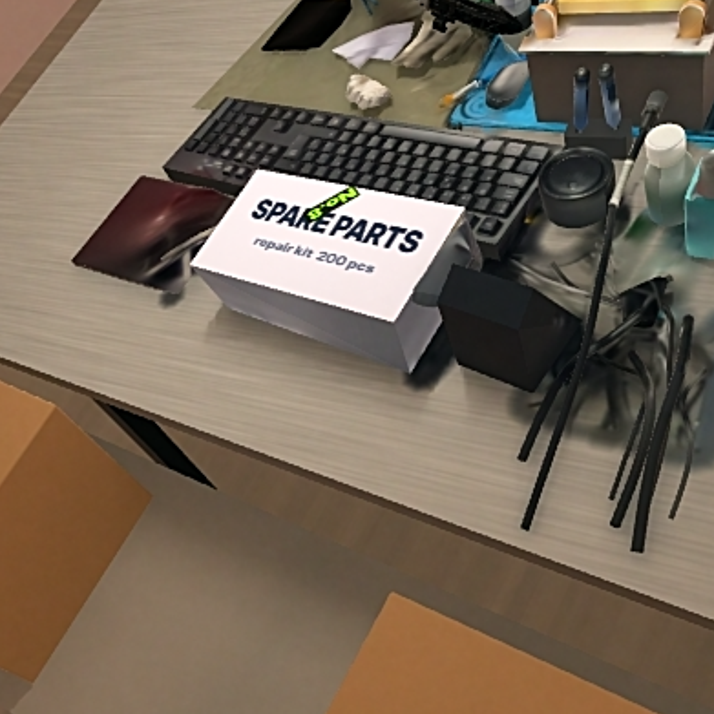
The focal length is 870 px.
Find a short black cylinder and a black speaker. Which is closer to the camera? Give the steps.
Short black cylinder: at (588, 185), depth ≈ 77.8 cm
Black speaker: at (481, 313), depth ≈ 68.9 cm
Compare the depths: 68.9 < 77.8
Closer to the camera: black speaker
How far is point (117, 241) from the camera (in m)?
1.050
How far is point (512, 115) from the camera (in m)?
0.909
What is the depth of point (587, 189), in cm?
77.9
